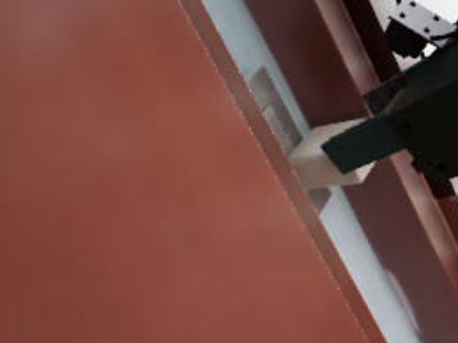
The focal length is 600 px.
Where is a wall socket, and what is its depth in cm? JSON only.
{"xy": [264, 87], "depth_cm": 42.8}
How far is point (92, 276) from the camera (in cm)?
21.9
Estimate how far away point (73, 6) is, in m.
0.238
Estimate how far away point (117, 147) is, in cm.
24.0
